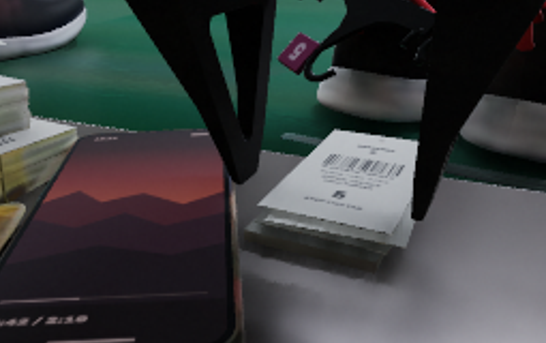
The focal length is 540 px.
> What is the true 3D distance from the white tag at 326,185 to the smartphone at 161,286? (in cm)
It comes to 8.1 cm.
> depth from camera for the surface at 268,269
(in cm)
Around 17.1 cm.
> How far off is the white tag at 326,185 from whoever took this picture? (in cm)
The white tag at 326,185 sits about 19.8 cm away.
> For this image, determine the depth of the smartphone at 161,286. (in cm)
Somewhere near 13.9 cm.
